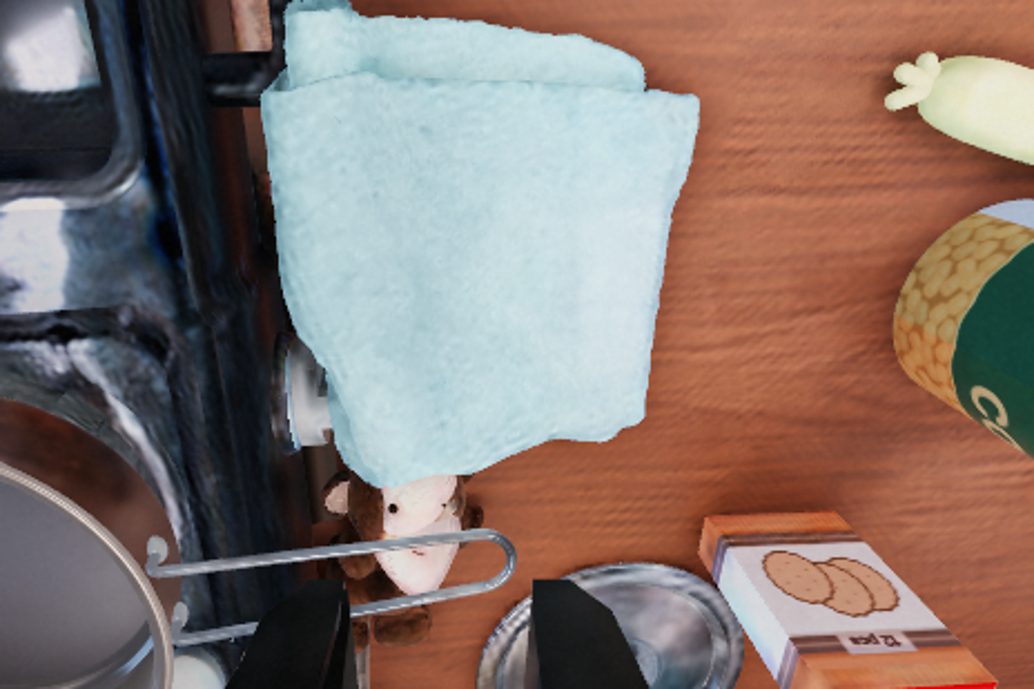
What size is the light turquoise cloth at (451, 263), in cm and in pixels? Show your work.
Physical size: about 11.4 cm
Edge pixels: (413, 481), (494, 26)
Size in the image = sqrt((494 - 413)^2 + (481 - 26)^2) = 462 px
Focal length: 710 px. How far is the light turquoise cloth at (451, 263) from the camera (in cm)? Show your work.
Distance = focal length * physical size / size in the image = 710 * 11.4 / 462 = 17.5 cm
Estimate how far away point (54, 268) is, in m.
0.147
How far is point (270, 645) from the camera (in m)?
0.096
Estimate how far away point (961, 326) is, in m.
0.194
